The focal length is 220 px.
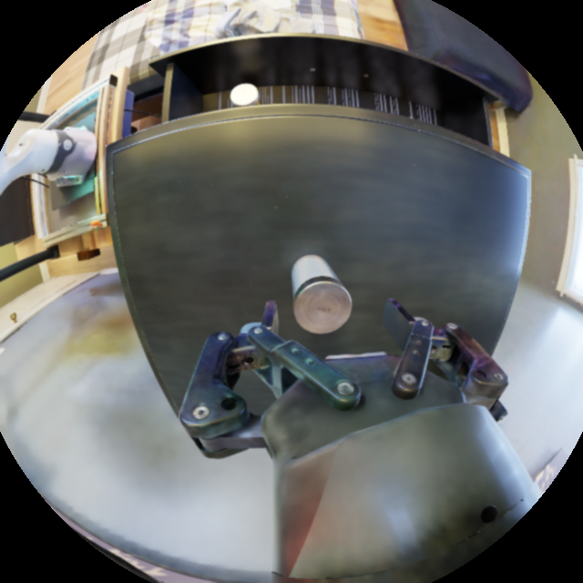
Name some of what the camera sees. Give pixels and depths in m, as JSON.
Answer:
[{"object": "glass jar", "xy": [304, 272], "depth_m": 0.188}]

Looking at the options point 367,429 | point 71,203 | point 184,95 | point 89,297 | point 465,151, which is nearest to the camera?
point 367,429

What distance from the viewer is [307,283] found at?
6.41 inches

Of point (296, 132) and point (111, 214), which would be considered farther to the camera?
point (111, 214)

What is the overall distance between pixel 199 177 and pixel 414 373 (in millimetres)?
250

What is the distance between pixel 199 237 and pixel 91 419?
505 mm

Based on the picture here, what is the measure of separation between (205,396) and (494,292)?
1.402ft

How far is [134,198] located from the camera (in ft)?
0.674

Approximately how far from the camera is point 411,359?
0.269ft

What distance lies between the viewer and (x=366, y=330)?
0.282 meters

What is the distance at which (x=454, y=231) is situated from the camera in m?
0.232

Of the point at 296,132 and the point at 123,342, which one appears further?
the point at 123,342

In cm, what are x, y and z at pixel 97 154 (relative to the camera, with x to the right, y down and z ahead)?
(-55.1, -39.1, 37.5)

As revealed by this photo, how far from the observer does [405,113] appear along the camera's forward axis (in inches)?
12.73

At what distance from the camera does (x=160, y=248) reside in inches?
9.11

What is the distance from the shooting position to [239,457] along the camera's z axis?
30.1cm

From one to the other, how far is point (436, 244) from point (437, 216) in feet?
0.119

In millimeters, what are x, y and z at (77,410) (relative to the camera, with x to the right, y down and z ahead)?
(-523, 291, 307)
